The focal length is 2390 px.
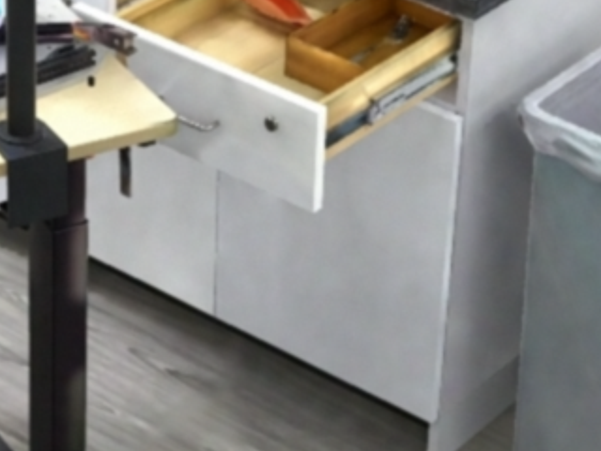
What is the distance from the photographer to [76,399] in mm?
3337

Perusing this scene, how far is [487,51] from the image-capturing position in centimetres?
346.5

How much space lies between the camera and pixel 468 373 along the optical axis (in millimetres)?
3808

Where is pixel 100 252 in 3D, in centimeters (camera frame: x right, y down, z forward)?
(-34.0, 4.6, 411.1)

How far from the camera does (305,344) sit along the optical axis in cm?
388.0

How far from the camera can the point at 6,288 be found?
421.5cm

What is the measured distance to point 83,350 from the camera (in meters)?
3.301

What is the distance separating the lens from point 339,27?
3.499m

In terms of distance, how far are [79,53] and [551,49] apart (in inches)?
34.58

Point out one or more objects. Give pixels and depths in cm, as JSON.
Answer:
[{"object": "red plate", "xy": [282, 8], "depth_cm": 348.5}]

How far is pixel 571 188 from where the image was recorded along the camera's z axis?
3.432 m

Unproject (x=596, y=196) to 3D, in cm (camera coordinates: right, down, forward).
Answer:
(42.3, -4.1, 340.8)
